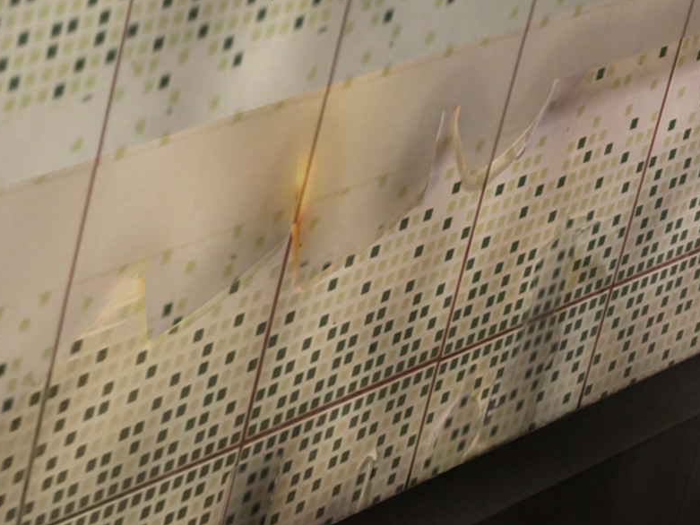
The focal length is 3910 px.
[request] Estimate the camera's range to the spot at (170, 42). Answer in a sentence.
[reply] Its depth is about 3.06 meters.
[request] Could you work out the distance between the spot at (170, 42) and the spot at (644, 415)? Answer in a sentence.
[reply] It comes to 1.20 meters.
[request] nearer the camera? the spot at (644, 415) or the spot at (111, 103)
Tell me briefly.
[reply] Going with the spot at (111, 103).
[request] Could you tell me how far apart the spot at (186, 11) and the spot at (111, 103) really are? Tell me briefly.
[reply] About 0.10 meters, straight-line.
[request] Depth estimate for the spot at (36, 45), please. Tell me briefly.
[reply] 2.91 meters.
[request] How far apart are the spot at (36, 45) and the spot at (13, 32) in real space, point to point? Tell me briefly.
[reply] roughly 0.03 meters
[request] Identify the one closer to the camera: the spot at (449, 17) or the spot at (13, 32). Answer in a sentence.
[reply] That's the spot at (13, 32).
[request] Give me the depth of the spot at (186, 11). Tell me briefly.
[reply] Roughly 3.06 meters from the viewpoint.
